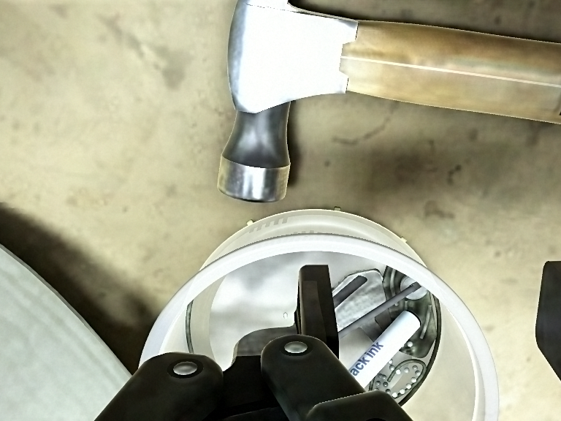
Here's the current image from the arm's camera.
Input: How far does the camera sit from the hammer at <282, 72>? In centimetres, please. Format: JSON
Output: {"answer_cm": 22.4}
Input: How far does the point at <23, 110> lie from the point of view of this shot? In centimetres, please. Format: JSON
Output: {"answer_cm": 25.2}
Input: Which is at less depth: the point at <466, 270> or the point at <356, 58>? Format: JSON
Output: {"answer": "point at <356, 58>"}
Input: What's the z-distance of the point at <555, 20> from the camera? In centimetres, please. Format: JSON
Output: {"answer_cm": 23.9}
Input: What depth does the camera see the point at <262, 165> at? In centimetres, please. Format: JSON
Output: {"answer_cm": 23.2}
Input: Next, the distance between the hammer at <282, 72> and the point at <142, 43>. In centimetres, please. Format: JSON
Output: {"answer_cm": 5.4}
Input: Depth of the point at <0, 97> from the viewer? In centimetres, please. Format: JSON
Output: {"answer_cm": 25.0}
